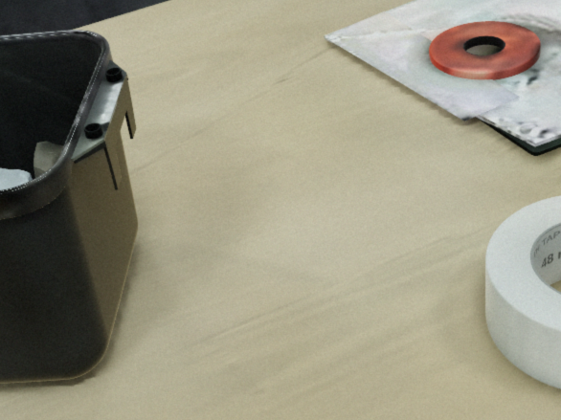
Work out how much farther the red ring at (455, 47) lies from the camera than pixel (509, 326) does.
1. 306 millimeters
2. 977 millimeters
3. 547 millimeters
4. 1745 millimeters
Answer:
1
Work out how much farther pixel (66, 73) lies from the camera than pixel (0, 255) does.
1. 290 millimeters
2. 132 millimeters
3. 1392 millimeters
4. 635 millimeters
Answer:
2
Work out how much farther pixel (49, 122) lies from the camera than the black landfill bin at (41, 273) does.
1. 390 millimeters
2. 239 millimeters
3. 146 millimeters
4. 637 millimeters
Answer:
3
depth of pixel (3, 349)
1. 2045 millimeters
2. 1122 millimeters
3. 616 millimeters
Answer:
3
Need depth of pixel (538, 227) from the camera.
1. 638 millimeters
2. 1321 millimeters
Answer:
1
